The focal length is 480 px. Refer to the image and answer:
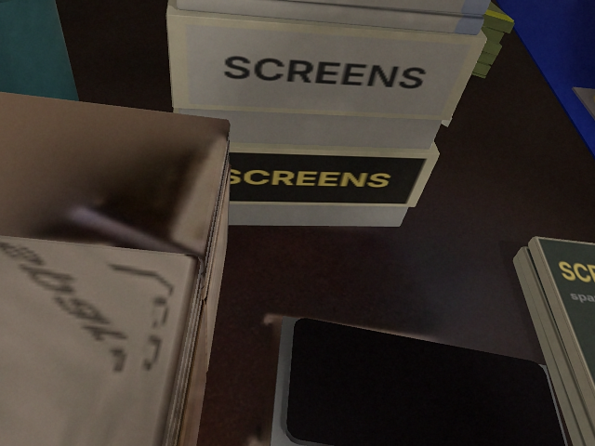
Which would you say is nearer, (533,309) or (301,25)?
(301,25)

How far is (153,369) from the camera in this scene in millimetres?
147

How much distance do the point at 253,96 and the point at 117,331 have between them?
176 millimetres

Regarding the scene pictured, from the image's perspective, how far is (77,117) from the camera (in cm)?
23.7

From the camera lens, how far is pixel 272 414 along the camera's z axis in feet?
0.936

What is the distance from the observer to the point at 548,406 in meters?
0.298

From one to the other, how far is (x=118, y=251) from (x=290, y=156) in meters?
0.172

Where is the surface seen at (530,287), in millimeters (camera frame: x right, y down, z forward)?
(171, 48, 358)

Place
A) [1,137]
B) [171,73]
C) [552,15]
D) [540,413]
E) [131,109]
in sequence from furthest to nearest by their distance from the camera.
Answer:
[552,15] > [540,413] > [171,73] > [131,109] > [1,137]

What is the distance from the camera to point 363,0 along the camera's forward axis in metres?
0.252

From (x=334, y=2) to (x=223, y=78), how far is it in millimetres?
74

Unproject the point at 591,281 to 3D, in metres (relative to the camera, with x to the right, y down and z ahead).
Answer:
(0.209, 0.041, 0.346)

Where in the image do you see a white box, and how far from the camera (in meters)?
[331,126], 0.315 meters

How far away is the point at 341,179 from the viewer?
0.347m

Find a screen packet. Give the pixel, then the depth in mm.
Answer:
(588, 441), 285 mm

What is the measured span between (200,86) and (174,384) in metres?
0.185

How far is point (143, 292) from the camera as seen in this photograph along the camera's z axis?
0.164 metres

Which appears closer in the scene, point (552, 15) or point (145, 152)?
point (145, 152)

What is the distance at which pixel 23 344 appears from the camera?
0.146 m
